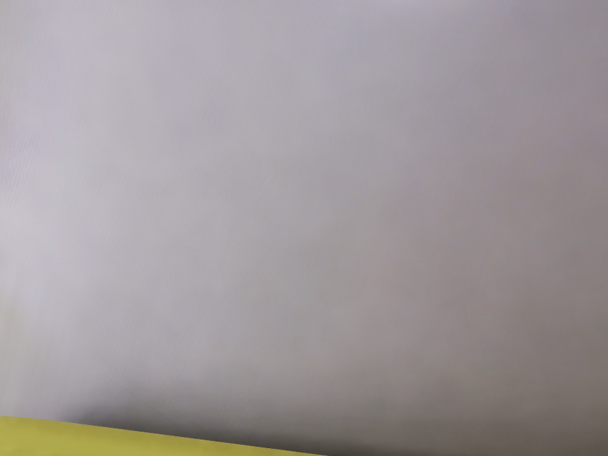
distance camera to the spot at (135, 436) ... 13.1 cm
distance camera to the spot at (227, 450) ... 12.6 cm
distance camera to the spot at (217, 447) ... 12.7 cm
